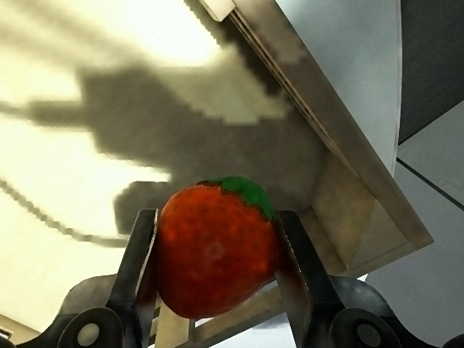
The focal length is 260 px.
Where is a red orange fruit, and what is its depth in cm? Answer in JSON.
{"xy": [239, 253], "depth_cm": 7.2}
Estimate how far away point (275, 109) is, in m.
0.132
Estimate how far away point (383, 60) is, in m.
0.125
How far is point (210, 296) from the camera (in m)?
0.073
